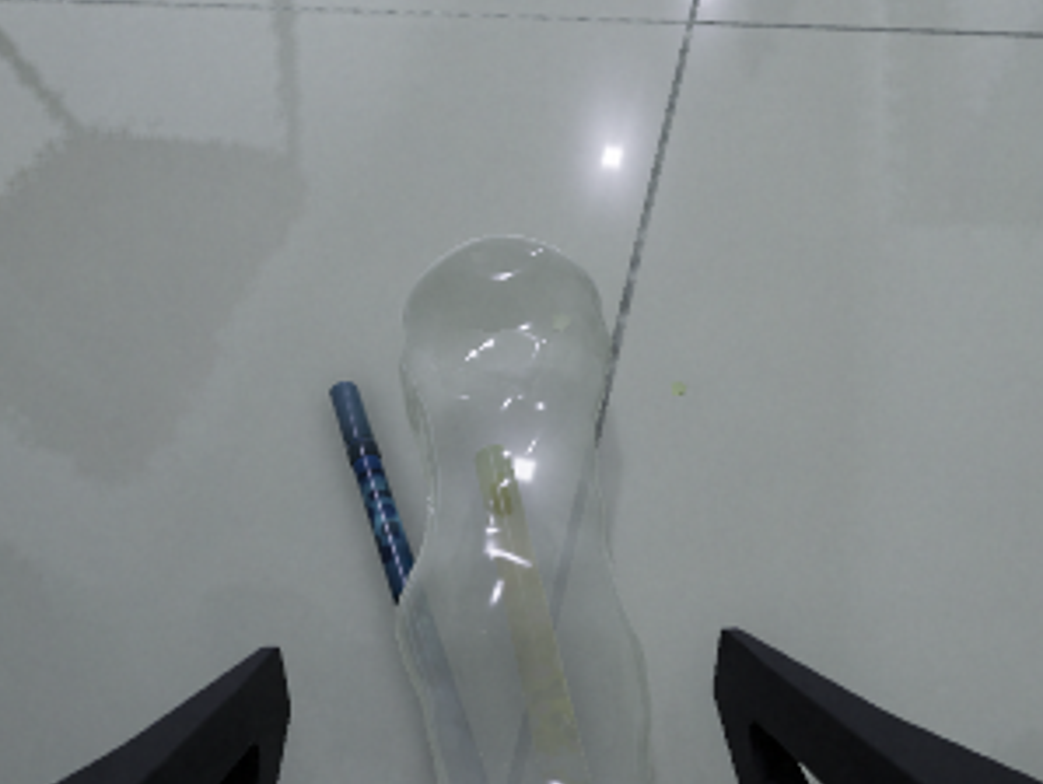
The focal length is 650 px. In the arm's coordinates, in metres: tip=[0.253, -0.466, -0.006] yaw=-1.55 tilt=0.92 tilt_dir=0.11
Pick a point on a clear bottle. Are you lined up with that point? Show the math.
Clear bottle: pixel (509, 526)
Going straight down, the gripper lands at: (505, 671)
Offset right in the image ≈ 0.002 m
Offset up in the image ≈ 0.025 m
Image right, in the arm's axes = (cos(yaw), sin(yaw)) = (cos(-1.55), sin(-1.55)) = (0.021, -1.000)
Image up, in the arm's axes = (-sin(yaw), cos(yaw)) = (1.000, 0.021)
Move = offset right * image right + offset up * image up = 0.002 * (0.021, -1.000) + 0.025 * (1.000, 0.021) = (0.025, -0.001) m
New position = tip + move = (0.253, -0.466) + (0.025, -0.001) = (0.278, -0.467) m
Distance to move = sqrt(0.025^2 + (-0.001)^2) = 0.025 m
Lined up (within 0.02 m)? 0.025 >= 0.02, so no
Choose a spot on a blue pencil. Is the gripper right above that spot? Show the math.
Blue pencil: pixel (376, 502)
Going straight down, the gripper lands at: (505, 671)
Offset right in the image ≈ -0.035 m
Offset up in the image ≈ 0.049 m
Image right, in the arm's axes = (cos(yaw), sin(yaw)) = (cos(-1.55), sin(-1.55)) = (0.021, -1.000)
Image up, in the arm's axes = (-sin(yaw), cos(yaw)) = (1.000, 0.021)
Move = offset right * image right + offset up * image up = -0.035 * (0.021, -1.000) + 0.049 * (1.000, 0.021) = (0.048, 0.036) m
New position = tip + move = (0.253, -0.466) + (0.048, 0.036) = (0.301, -0.430) m
Distance to move = sqrt(0.048^2 + 0.036^2) = 0.060 m
Lined up (within 0.02 m)? 0.060 >= 0.02, so no
